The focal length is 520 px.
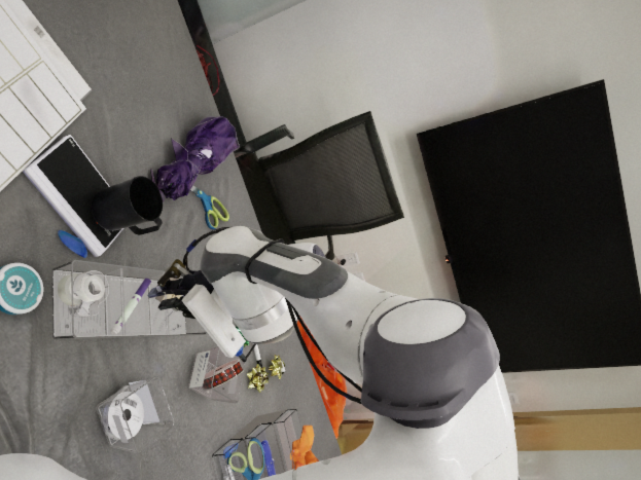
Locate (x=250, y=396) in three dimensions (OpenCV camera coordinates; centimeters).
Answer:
(-17.5, 39.2, 128.0)

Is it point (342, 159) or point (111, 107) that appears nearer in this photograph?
point (111, 107)

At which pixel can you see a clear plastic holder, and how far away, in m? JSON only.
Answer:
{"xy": [151, 427], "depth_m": 0.927}

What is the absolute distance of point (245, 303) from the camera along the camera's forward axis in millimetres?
713

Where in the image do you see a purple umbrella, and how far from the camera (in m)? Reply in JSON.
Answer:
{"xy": [203, 147], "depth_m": 1.222}

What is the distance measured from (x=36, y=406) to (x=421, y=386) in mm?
679

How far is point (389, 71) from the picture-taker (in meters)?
2.380

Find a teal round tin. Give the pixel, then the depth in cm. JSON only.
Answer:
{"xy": [10, 295], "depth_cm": 75.8}

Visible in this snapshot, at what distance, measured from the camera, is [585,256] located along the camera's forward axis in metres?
2.212

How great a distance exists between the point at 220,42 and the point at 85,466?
2246 millimetres

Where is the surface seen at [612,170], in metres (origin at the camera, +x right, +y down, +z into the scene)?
(1.144, -0.273, 2.069)

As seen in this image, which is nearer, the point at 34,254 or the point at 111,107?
the point at 34,254

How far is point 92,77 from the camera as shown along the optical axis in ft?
3.344

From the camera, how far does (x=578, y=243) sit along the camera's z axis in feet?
7.236

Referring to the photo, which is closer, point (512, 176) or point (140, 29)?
point (140, 29)

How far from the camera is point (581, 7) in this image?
6.758ft

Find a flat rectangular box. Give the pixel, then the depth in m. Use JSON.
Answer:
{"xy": [55, 174], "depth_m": 0.876}

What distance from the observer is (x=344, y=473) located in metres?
0.336

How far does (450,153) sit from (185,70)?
4.372 ft

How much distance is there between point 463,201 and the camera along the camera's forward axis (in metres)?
2.332

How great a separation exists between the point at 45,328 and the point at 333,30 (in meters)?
1.998
